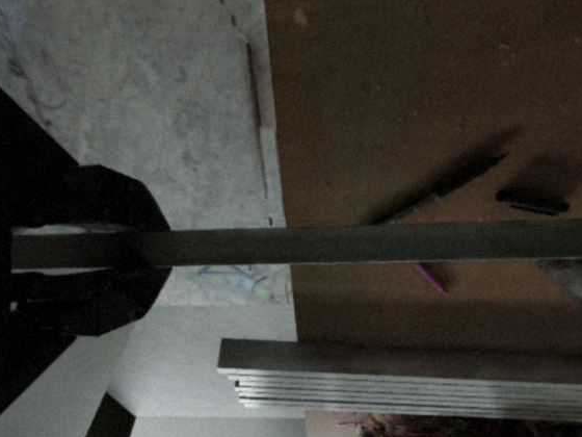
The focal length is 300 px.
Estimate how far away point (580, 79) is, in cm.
20.5
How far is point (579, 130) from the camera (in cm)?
22.8
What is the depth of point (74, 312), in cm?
11.0
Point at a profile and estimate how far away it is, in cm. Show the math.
Location: (434, 238)
Edges: (338, 225), (339, 263)
Size in pixels = sqrt((339 - 338)^2 + (263 - 225)^2) = 38 px
Actual size ≈ 2.0 cm
Distance from the camera = focal length * actual size / size in pixels = 300 * 2.0 / 38 = 15.8 cm
